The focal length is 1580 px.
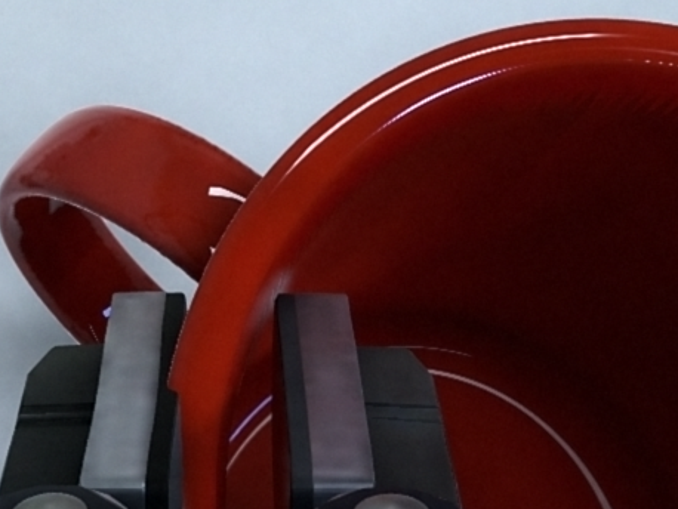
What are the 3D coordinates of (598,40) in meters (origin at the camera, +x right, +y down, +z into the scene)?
(0.024, -0.020, 0.149)

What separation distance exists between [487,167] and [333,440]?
0.167ft

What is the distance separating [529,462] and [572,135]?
0.070 meters

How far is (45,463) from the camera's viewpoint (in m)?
0.126

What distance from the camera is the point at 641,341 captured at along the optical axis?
0.201 metres

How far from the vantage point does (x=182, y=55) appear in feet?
0.811

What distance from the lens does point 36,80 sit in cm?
24.4

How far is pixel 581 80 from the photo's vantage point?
0.492ft

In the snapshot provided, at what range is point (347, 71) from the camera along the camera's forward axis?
0.247 m

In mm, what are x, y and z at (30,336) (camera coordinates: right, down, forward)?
(-45, 12, 230)

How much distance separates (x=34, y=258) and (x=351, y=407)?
0.071 m

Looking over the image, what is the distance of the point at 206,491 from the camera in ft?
0.416

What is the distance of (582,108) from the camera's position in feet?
0.506

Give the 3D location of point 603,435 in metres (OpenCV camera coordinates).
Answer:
(0.036, 0.025, 0.219)

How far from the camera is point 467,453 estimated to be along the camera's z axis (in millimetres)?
215
